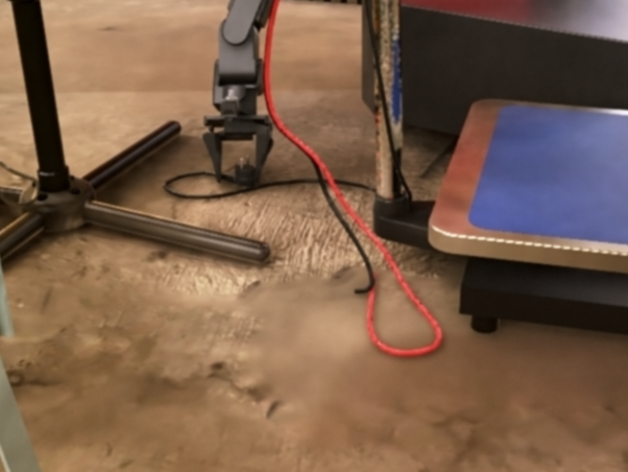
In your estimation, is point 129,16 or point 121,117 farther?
point 129,16

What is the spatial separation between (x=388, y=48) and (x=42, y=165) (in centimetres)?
53.7

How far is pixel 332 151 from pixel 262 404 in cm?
67.0

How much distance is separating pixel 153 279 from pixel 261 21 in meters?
0.48

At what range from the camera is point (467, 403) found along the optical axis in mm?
1128

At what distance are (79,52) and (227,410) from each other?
4.147 ft

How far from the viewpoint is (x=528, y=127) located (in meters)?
1.39

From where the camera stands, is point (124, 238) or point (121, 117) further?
point (121, 117)

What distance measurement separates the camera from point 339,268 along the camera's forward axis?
138.4 centimetres

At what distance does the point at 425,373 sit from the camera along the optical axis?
1178mm

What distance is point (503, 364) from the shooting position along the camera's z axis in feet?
3.89

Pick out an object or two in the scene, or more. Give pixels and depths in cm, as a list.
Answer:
- power cord (380, 85): 121.5 cm
- standing fan (70, 206): 145.8 cm

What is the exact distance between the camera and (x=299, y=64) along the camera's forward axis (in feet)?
6.87

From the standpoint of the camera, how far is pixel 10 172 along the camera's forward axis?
65.60 inches

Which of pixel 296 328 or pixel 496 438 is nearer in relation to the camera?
pixel 496 438

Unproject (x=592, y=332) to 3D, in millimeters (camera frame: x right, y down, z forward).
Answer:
(347, 121, 1238)

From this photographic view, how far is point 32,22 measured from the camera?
4.464 ft

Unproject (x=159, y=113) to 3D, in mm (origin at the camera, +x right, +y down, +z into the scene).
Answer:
(-285, -227, 1874)
